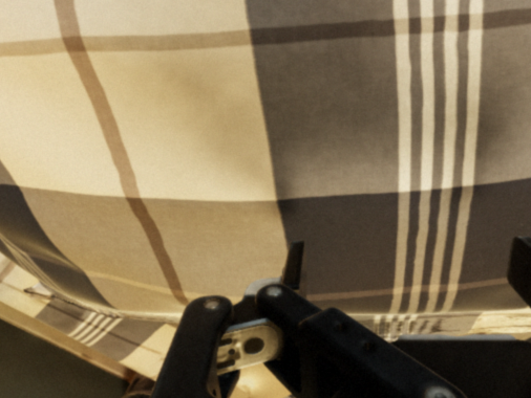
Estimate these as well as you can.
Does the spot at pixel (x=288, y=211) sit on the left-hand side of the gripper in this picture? Yep.
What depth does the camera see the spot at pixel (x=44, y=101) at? Approximately 17.4 centimeters.
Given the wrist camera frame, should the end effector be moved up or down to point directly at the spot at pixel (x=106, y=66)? Up.
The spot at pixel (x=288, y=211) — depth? Approximately 18.6 centimeters.
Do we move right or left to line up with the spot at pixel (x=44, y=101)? Left.
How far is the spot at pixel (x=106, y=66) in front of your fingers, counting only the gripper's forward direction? Approximately 1.2 centimeters.
